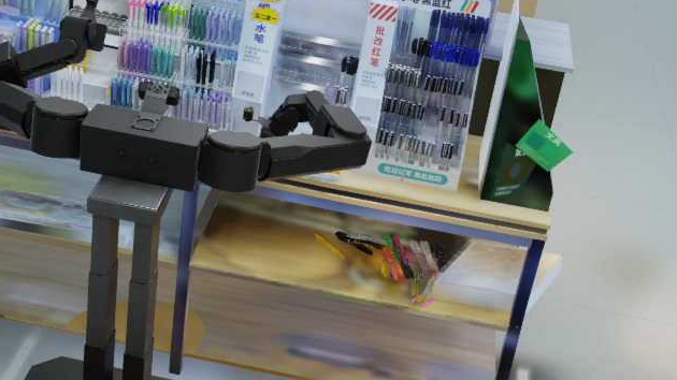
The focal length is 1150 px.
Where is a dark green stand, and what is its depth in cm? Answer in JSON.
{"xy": [518, 136], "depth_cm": 301.6}
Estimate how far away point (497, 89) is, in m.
3.155
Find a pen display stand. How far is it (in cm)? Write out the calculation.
Location: (411, 77)
Edge pixels: (359, 73), (474, 95)
Apparent span = sqrt((474 - 359)^2 + (95 - 73)^2) = 117 px
Actual span: about 32.2 cm
Distance from the camera = focal length * actual span / apparent span = 1150 * 32.2 / 117 = 316.5 cm
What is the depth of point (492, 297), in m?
3.237
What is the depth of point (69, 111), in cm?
253.6
